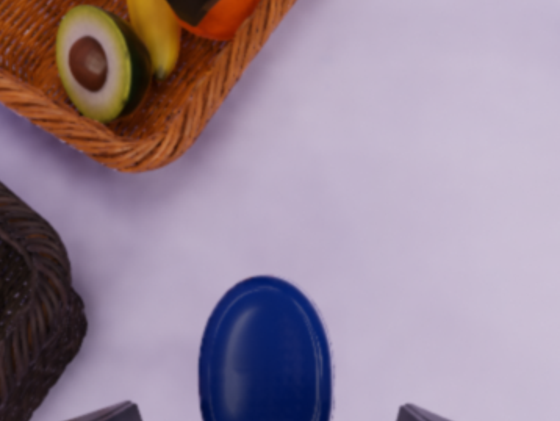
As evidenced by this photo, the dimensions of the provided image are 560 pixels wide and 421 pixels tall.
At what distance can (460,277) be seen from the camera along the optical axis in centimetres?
29.2

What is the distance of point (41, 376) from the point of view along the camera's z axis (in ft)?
0.817

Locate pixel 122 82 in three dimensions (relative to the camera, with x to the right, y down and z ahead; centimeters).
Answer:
(-8.8, -7.1, 28.4)

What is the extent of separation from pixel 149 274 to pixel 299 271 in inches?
3.34

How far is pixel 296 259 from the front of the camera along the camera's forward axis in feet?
0.981

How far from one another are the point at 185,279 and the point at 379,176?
0.421 ft

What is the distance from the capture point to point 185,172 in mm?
320

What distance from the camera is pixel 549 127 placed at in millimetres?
325

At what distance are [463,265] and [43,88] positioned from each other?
0.970 ft

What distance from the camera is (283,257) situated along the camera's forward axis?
300 millimetres

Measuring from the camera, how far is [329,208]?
0.309m

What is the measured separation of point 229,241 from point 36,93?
0.136 m

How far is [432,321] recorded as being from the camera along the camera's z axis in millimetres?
284

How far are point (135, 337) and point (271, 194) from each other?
0.113m

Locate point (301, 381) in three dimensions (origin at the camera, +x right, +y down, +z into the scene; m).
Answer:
(0.005, 0.039, 0.118)

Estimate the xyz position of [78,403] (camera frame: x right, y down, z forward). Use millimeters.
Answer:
(-111, 108, 271)

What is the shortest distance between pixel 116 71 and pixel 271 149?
0.104 meters

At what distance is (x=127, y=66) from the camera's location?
0.921 feet
